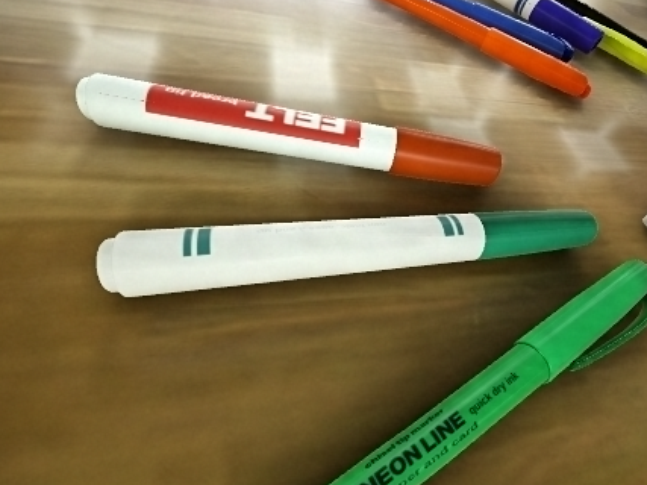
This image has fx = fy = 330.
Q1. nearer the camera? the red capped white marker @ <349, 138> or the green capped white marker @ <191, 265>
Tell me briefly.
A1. The green capped white marker, I think.

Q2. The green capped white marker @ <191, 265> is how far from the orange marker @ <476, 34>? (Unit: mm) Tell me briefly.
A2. 185 millimeters or so.

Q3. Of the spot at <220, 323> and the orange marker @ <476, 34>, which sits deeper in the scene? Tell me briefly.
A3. The farther one is the orange marker @ <476, 34>.

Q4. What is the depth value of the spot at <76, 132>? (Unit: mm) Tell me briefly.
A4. Around 111 millimeters.

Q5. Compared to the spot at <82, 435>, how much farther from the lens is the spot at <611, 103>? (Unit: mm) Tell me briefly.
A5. Roughly 94 millimeters farther from the camera.

